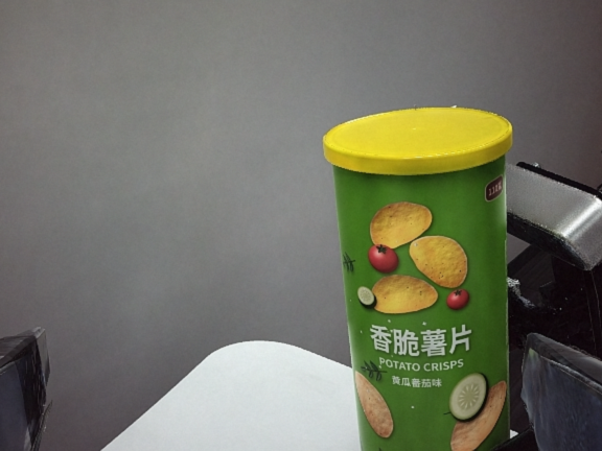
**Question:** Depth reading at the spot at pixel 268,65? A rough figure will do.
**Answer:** 107 centimeters

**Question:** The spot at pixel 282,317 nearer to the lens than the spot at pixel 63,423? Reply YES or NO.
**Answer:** NO

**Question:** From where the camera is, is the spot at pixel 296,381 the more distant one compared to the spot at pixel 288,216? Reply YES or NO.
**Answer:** NO

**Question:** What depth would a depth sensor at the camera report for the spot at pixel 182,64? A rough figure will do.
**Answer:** 92 centimeters

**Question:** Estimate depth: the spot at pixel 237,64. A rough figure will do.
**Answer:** 101 centimeters

